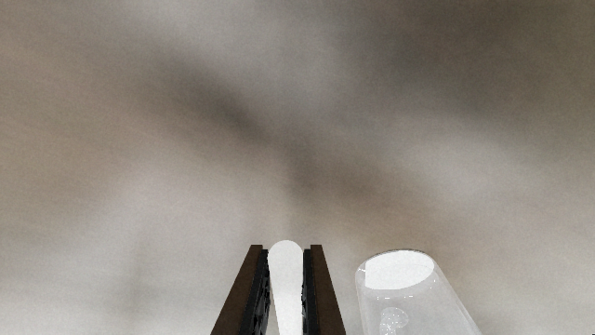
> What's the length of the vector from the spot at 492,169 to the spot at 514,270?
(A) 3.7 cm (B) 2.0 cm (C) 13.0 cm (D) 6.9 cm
C
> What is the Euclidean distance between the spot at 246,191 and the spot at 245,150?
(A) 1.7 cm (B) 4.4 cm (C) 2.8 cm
C
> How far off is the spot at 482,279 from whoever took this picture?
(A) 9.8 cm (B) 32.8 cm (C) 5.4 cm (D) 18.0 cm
D
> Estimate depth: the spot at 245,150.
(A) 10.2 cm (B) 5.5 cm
A
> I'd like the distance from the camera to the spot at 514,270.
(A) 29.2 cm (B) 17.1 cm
B
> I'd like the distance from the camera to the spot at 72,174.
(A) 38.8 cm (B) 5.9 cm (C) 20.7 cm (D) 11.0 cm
D
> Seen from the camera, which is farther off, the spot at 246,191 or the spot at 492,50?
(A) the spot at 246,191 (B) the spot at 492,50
A
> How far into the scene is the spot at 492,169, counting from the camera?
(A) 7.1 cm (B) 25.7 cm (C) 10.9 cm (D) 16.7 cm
C
